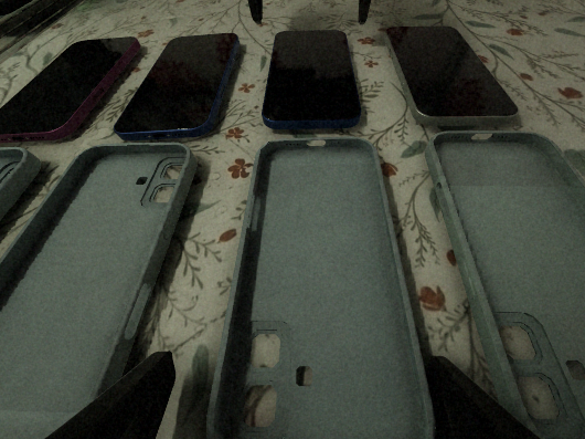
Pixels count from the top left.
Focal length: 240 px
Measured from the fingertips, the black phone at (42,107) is 26.8 centimeters away.
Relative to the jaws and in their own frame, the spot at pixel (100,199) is 12.0 centimeters left, 4.0 centimeters up and 7.7 centimeters forward.
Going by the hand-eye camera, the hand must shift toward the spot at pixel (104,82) up.
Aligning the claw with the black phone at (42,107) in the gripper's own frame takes 20.4 centimeters left and 9.2 centimeters up.
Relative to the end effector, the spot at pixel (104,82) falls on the left.
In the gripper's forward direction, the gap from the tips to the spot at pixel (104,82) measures 17.4 centimeters.
